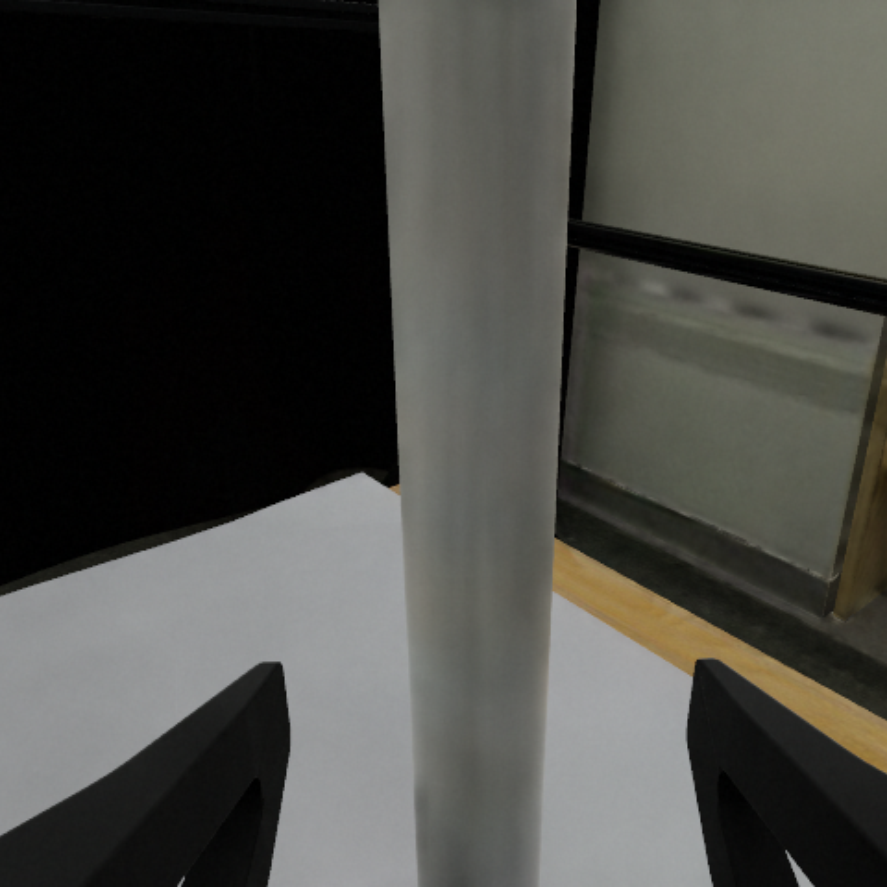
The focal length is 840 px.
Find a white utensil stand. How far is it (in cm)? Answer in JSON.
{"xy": [461, 104], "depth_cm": 7.6}
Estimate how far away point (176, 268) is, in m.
1.644
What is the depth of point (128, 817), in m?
0.068
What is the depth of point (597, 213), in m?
1.765
